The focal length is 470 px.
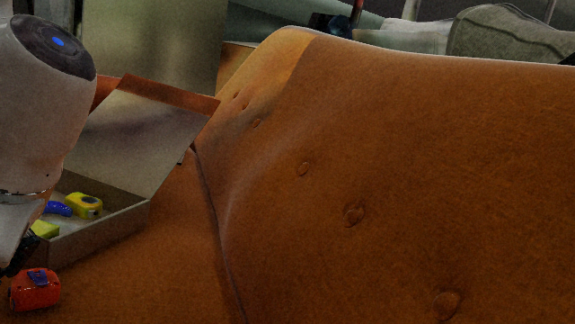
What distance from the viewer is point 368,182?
1.743 feet

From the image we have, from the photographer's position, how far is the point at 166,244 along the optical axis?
2.716ft

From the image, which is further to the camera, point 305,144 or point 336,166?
point 305,144

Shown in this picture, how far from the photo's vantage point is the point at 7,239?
0.39m

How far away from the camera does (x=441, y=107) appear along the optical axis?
1.765ft

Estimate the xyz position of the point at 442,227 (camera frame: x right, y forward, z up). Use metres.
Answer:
(0.133, 0.399, -0.056)

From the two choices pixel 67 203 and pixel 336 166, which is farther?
pixel 67 203

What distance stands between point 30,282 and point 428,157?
496 mm

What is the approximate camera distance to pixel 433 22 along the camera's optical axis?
58.31 inches

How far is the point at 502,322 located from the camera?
12.25 inches

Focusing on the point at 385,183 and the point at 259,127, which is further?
the point at 259,127

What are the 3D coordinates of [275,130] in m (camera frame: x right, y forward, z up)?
(-0.023, 0.889, 0.059)

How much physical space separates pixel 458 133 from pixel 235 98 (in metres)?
0.89

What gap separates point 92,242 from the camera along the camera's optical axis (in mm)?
731

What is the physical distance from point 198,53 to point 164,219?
2.945ft

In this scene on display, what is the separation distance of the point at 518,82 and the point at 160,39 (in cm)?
137.1

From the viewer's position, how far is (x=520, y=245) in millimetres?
339
